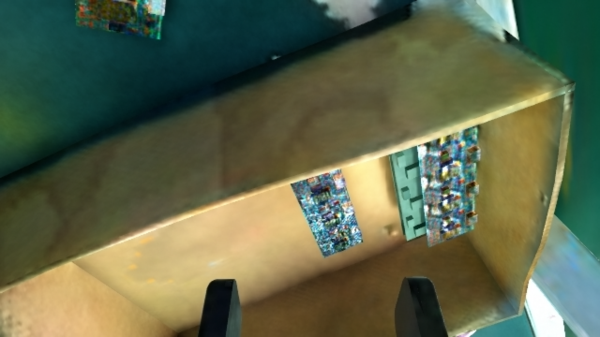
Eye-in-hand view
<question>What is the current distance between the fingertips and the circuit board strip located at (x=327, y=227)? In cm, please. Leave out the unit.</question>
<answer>16.2</answer>
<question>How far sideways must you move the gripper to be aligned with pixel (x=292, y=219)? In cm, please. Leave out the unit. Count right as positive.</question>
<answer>-1.0</answer>
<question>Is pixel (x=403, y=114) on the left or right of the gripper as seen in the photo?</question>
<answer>right</answer>
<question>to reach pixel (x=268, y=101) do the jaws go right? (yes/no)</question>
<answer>no</answer>
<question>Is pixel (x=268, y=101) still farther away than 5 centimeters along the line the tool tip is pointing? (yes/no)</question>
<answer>yes</answer>
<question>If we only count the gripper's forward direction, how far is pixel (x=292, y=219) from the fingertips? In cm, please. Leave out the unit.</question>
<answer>11.6</answer>
